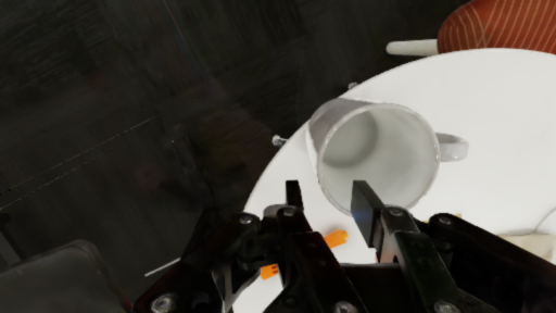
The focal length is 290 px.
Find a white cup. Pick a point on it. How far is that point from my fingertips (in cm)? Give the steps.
Where the fingertips would meet: at (324, 194), depth: about 17.1 cm
White cup: at (381, 132), depth: about 30.2 cm
Ahead = object depth - fingertip depth = 30.2 - 17.1 = 13.1 cm
Right of the fingertips: about 8.2 cm
Down from the fingertips: about -4.9 cm
Straight-line distance = sqrt(ahead^2 + right^2 + down^2) = sqrt(13.1^2 + 8.2^2 + (-4.9)^2) = 16.2 cm
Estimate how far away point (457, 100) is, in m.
0.319
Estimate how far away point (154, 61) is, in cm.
100.8
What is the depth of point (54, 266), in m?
0.358
